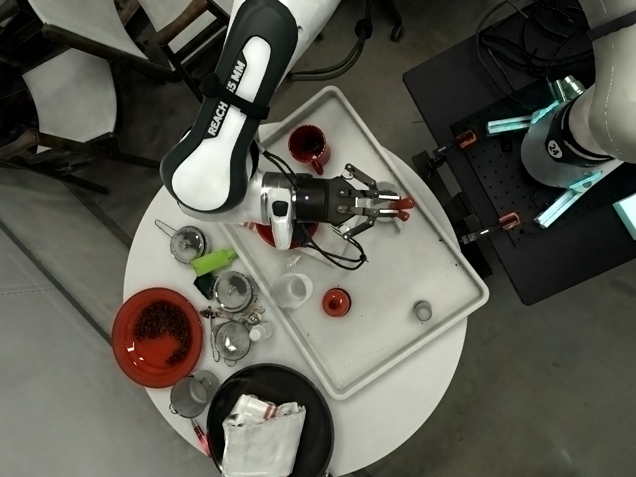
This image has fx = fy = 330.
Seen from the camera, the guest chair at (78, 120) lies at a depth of 58 inches.
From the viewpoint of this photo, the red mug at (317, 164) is 31 inches away.
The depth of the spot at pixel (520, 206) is 26 inches.
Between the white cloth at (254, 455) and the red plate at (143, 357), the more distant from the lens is the red plate.
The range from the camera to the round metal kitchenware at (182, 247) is 35 inches.
